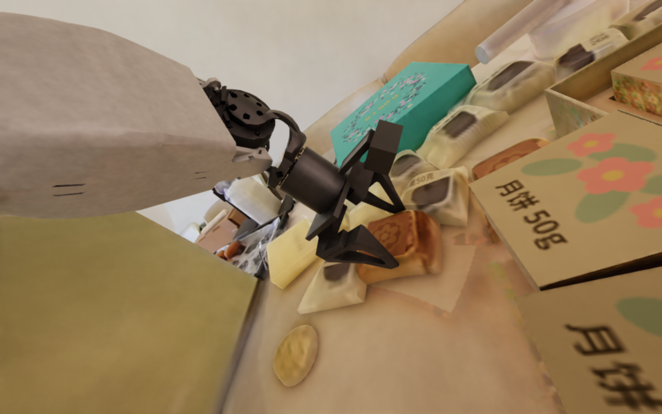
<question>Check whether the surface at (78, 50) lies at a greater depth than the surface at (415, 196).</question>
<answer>no</answer>
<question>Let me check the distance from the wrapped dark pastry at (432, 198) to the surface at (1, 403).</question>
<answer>0.466 m</answer>
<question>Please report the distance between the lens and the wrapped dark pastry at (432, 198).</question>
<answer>0.297 m</answer>
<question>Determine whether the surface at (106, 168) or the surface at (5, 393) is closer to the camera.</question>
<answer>the surface at (106, 168)</answer>
